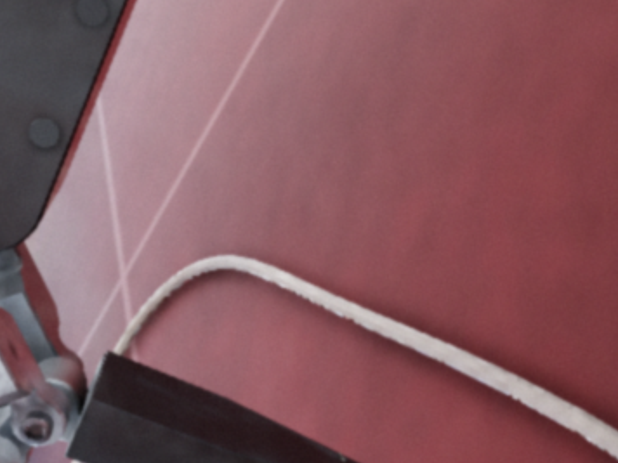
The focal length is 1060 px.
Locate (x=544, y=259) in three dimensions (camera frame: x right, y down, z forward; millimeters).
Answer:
(77, 9, 341)

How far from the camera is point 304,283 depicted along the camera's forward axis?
1.533ft

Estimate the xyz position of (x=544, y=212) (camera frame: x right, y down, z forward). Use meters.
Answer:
(0.078, -0.006, 0.348)

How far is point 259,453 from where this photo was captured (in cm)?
19.3

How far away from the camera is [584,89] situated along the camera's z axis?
1.149 ft

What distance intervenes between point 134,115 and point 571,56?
18.39 inches

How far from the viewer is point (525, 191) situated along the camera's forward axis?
361mm

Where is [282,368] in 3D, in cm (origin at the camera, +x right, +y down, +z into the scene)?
(-1.1, 6.1, 47.4)

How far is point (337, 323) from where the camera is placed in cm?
44.3

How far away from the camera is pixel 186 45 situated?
28.44 inches

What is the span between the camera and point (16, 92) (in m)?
0.166

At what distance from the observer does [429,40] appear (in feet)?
1.472

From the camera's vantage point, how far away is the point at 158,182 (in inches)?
27.17
